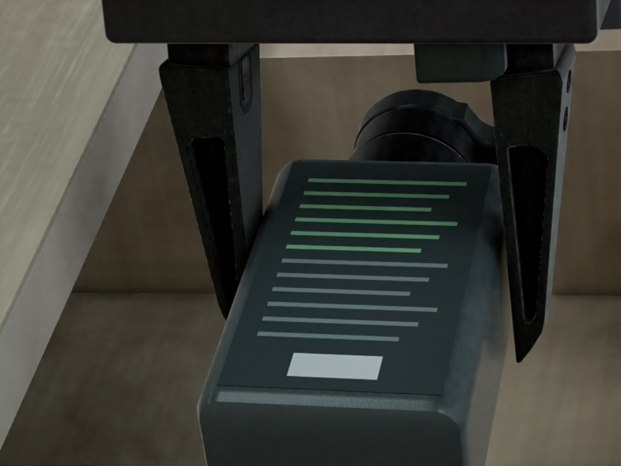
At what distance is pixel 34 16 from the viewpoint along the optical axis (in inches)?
25.45

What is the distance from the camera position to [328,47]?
0.705 metres

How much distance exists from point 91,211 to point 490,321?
12.3 centimetres

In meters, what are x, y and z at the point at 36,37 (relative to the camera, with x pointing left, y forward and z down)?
(0.077, 0.637, -0.055)

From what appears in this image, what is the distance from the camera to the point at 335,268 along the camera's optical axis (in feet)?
1.739

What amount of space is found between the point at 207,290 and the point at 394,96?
190 millimetres

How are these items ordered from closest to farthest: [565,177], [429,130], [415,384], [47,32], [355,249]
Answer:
[415,384], [355,249], [429,130], [47,32], [565,177]

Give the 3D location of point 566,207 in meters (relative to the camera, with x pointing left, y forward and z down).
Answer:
(-0.081, 0.718, -0.008)

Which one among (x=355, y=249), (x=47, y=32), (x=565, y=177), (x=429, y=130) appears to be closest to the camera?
(x=355, y=249)

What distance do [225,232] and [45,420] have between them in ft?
0.646

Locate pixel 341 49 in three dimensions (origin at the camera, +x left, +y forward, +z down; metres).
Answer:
(-0.009, 0.703, -0.057)

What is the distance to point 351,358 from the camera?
0.502 m

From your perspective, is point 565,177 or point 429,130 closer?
point 429,130

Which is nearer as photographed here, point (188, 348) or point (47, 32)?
point (47, 32)

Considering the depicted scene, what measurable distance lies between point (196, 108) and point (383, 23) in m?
0.055

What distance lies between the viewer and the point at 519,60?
0.513 metres

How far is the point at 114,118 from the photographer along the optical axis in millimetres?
609

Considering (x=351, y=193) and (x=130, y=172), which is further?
(x=130, y=172)

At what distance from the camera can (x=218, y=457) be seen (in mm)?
506

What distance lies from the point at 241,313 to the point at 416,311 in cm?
4.0

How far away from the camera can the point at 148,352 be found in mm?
749

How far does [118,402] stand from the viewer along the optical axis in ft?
2.395

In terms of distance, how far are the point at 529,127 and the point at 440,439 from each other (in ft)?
0.251
